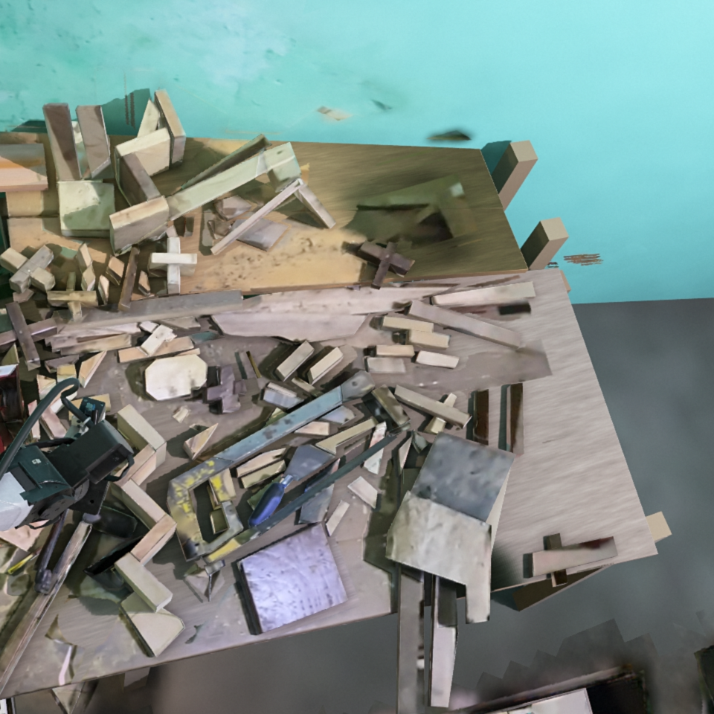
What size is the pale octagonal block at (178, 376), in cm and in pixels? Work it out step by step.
Physical size ~ 9.6 cm
Endpoints: (145, 381), (207, 373)
Size in pixels = sqrt((207 - 145)**2 + (381 - 373)**2) = 63 px
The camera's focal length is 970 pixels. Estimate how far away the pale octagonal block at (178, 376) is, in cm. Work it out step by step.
Distance = focal length * physical size / size in pixels = 970 * 9.6 / 63 = 147.8 cm
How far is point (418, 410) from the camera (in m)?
1.664
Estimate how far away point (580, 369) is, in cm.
180.2
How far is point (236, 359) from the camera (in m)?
1.589
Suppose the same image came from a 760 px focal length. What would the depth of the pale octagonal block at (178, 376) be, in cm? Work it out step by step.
Distance = focal length * physical size / size in pixels = 760 * 9.6 / 63 = 115.8 cm
